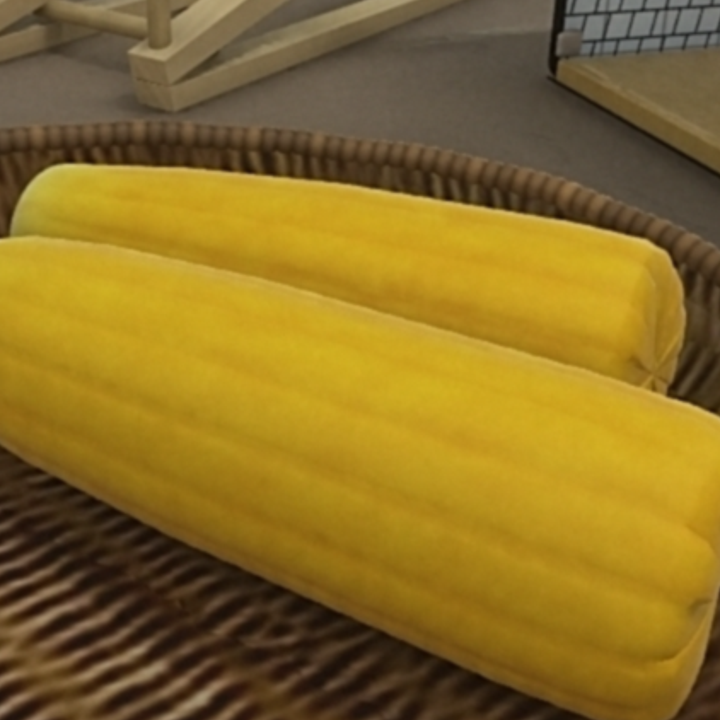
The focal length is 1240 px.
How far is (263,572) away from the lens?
210mm

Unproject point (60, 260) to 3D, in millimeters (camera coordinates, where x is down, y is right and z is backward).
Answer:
(-19, -56, -233)

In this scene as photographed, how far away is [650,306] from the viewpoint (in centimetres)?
23.0

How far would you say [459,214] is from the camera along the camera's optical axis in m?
0.247

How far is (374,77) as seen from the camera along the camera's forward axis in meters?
0.517

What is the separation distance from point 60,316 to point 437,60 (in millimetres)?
356

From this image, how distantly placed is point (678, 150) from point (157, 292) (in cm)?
27.9

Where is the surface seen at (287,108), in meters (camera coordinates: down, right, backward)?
(-0.098, -0.028, -0.477)

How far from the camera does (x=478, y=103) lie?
49.3 cm

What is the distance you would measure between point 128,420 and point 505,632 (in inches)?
2.84

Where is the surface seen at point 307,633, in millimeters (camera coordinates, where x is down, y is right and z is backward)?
(47, -9, -217)

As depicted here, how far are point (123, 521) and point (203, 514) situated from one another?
0.039m

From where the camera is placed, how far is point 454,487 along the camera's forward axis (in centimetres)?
18.4

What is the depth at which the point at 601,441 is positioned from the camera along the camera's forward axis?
0.594 feet

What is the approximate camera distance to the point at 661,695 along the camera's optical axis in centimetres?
17.8

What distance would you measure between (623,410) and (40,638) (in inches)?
4.11

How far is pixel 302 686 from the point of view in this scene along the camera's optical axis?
20.6 cm

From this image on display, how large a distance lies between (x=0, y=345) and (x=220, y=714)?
0.253 feet
